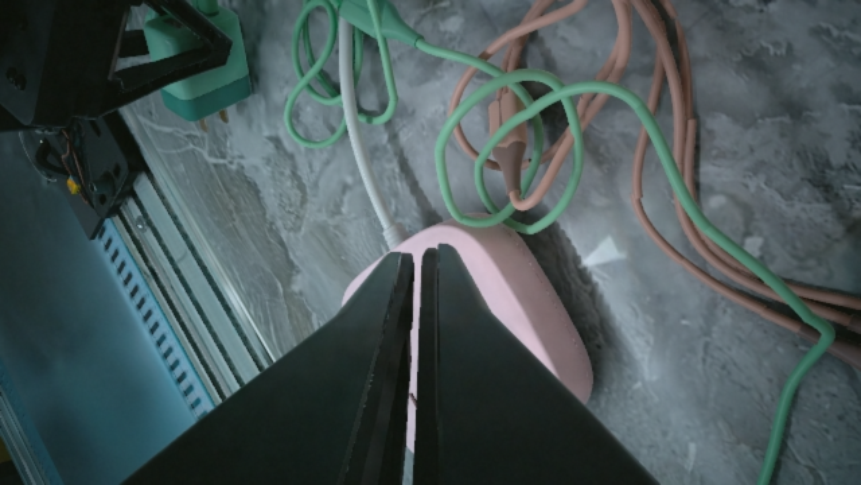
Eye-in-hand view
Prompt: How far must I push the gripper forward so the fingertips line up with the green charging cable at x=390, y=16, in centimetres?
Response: 15.2 centimetres in the pointing direction.

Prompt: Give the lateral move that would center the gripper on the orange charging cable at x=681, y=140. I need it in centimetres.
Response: Close to 8.7 centimetres right.

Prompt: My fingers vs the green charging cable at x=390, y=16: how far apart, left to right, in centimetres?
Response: 1.2 centimetres left to line up with the green charging cable at x=390, y=16.

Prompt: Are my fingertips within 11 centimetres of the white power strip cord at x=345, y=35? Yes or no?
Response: no

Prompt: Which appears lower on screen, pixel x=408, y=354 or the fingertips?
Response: In the photo, pixel x=408, y=354 appears lower than the fingertips.

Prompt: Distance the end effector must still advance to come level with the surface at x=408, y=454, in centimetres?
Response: About 11.2 centimetres.

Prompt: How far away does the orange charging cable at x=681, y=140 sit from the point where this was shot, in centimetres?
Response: 20.5 centimetres, roughly.

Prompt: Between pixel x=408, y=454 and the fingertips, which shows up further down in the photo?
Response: In the photo, pixel x=408, y=454 appears further down.

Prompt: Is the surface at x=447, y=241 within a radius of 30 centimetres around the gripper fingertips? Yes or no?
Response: yes

